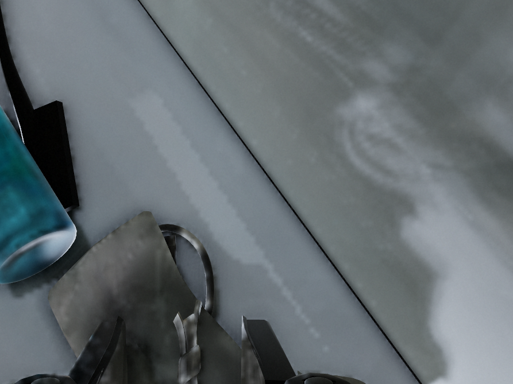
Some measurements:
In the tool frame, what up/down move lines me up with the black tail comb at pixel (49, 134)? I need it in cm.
The up/down move of the end effector in its own frame that lines it up with the black tail comb at pixel (49, 134) is 5.7 cm up.
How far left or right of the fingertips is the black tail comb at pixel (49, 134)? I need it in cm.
Should be 4.6 cm to the left.
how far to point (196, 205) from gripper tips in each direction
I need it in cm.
0.4 cm to the right, 3.3 cm up and 4.9 cm forward, gripper frame.
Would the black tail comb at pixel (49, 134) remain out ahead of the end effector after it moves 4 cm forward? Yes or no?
yes
